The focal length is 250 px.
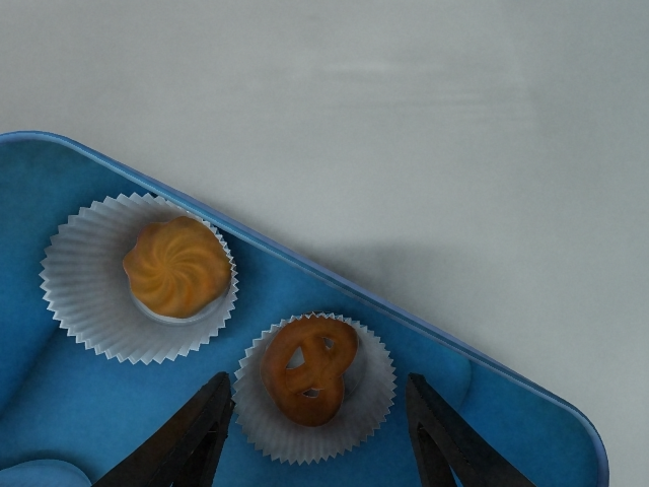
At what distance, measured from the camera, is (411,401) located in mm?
86

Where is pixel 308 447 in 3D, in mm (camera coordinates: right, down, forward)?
(-6, 80, 96)

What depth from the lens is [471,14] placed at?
131 mm

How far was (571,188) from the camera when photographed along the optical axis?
0.430 feet

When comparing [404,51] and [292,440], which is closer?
[292,440]

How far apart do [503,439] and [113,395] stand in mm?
163

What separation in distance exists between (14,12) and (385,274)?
213mm

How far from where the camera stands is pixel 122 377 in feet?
0.358

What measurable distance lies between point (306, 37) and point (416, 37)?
2.24 inches

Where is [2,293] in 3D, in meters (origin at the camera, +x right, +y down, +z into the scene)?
(-0.106, 0.017, 0.081)

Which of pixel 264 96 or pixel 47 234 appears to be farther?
pixel 264 96

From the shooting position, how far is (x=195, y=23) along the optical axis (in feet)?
0.395

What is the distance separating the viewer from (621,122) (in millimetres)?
135

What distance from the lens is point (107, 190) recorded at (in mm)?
96

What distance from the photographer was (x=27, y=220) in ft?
0.253

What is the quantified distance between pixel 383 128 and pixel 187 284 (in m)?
0.116
